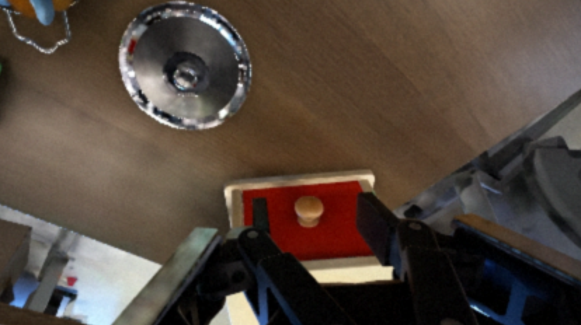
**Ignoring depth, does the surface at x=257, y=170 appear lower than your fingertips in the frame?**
No.

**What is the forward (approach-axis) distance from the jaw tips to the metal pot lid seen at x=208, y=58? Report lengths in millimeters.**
90 mm forward.

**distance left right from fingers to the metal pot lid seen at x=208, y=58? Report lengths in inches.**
Just about 2.5 in left.

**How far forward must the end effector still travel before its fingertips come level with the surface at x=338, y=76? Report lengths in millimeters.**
About 101 mm along the axis.

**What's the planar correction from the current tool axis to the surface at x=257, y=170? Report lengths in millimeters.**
Move 24 mm left and 21 mm down.

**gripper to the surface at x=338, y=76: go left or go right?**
Hmm, right.

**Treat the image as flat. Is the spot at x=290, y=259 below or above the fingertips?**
In the image, the spot at x=290, y=259 is below the fingertips.

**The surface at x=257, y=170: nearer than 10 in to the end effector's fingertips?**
yes

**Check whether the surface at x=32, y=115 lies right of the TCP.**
no

